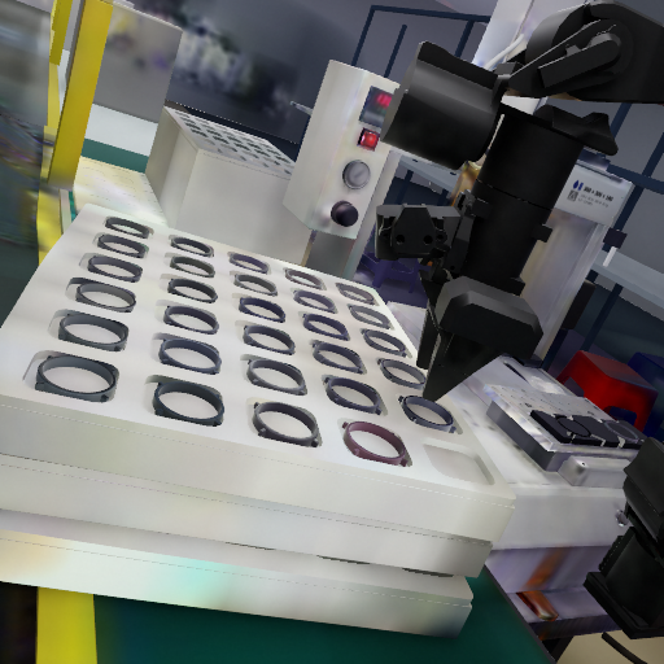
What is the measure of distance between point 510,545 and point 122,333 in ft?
1.545

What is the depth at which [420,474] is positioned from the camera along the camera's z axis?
0.444 m

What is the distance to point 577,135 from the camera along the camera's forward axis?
16.30 inches

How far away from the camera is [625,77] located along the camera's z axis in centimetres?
39.6

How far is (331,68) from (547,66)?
0.588 m

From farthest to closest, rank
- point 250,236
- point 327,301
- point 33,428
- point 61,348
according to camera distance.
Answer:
point 250,236 > point 327,301 > point 61,348 > point 33,428

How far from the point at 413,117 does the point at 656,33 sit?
0.152 m

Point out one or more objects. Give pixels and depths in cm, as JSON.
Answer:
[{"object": "fixture plate", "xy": [528, 420], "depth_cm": 80.7}, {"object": "white parts tray", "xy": [453, 494], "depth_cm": 44.7}]

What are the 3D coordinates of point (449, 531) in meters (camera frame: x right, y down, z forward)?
(0.083, 0.141, 0.458)

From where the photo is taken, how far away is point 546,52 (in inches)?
15.23

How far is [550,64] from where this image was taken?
1.249 feet

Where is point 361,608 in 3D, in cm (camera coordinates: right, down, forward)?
(2.0, 19.1, 44.6)

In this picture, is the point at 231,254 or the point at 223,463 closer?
the point at 223,463

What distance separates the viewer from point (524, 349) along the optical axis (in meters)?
0.393

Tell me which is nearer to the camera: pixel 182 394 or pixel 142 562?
pixel 142 562

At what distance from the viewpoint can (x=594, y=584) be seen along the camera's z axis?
589 mm

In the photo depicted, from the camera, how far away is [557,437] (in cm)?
78.4

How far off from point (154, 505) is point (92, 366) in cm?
9.8
